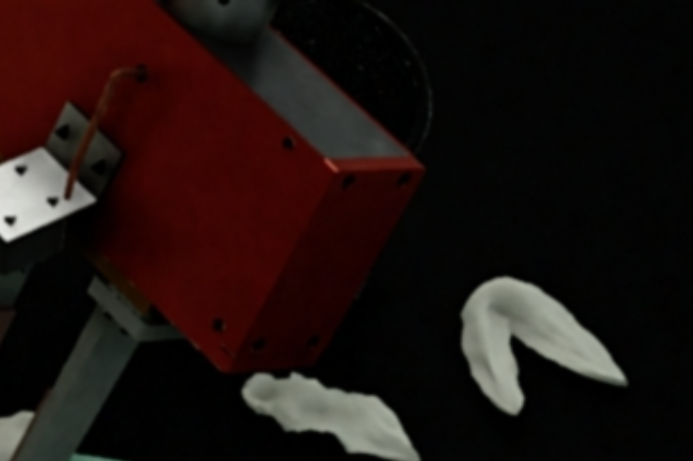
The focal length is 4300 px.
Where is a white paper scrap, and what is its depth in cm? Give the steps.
Location: (365, 428)
Edge pixels: (241, 389), (407, 438)
Size in pixels = √((407 − 241)² + (438 − 389)²) = 173 px
Real size ≈ 5.8 cm
Distance from the camera = focal length × real size / size in pixels = 4300 × 5.8 / 173 = 144.2 cm
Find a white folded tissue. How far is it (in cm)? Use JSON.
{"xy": [496, 321], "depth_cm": 147.0}
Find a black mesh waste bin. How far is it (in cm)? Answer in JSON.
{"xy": [417, 76], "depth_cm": 141.1}
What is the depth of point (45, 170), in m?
1.29
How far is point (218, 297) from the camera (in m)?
1.26
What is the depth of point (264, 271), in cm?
124.5
